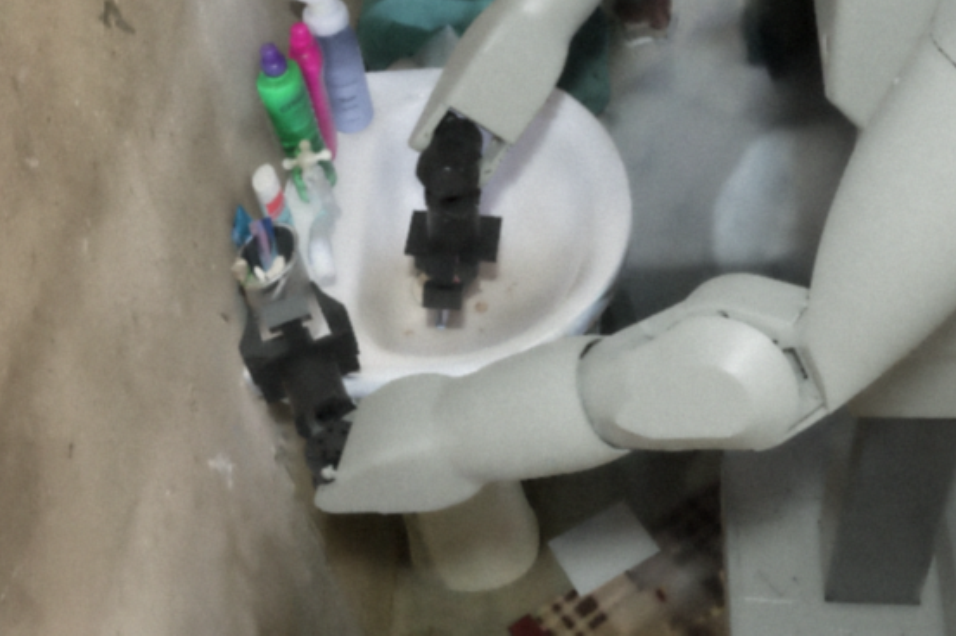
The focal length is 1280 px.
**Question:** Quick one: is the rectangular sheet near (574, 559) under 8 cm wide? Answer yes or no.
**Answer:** no

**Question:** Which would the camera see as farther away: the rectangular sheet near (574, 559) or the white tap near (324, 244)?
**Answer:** rectangular sheet

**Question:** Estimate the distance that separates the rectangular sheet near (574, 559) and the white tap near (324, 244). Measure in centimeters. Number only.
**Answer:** 94

